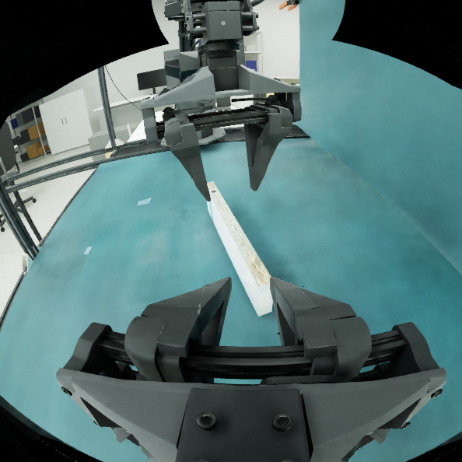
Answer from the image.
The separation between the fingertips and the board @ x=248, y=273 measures 7.0 cm.
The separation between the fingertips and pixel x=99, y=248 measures 29.4 cm.
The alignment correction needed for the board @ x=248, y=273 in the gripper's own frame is 0.2 cm left and 3.6 cm down.
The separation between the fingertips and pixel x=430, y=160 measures 37.1 cm.
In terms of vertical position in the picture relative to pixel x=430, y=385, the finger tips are further up.
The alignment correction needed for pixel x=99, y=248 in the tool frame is 24.5 cm left and 6.6 cm down.
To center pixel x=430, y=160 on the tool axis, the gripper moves 31.1 cm right and 8.0 cm up.
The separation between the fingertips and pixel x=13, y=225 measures 41.1 cm.
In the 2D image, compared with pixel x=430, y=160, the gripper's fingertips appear lower.
